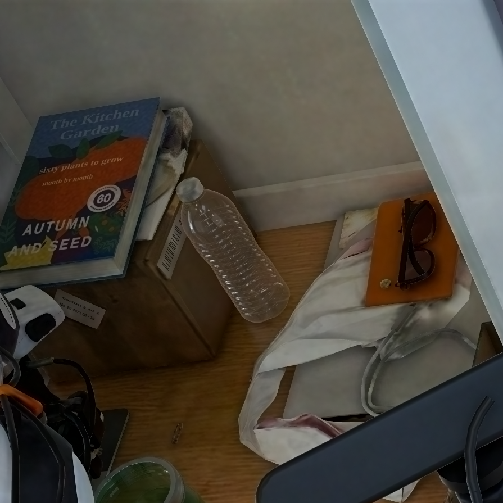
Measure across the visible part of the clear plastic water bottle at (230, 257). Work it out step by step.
True size ≈ 5.7 cm
Endpoints: (212, 269), (256, 241)
Size in the image = √((256 - 212)² + (269 - 241)²) = 52 px
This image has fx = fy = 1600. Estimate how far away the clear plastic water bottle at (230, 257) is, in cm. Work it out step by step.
Distance = focal length · true size / size in the image = 1600 · 5.7 / 52 = 175.4 cm
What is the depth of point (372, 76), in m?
1.728
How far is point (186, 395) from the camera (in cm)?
174.6
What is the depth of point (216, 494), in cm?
162.1
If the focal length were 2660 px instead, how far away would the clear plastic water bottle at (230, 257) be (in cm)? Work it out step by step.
Distance = focal length · true size / size in the image = 2660 · 5.7 / 52 = 291.6 cm
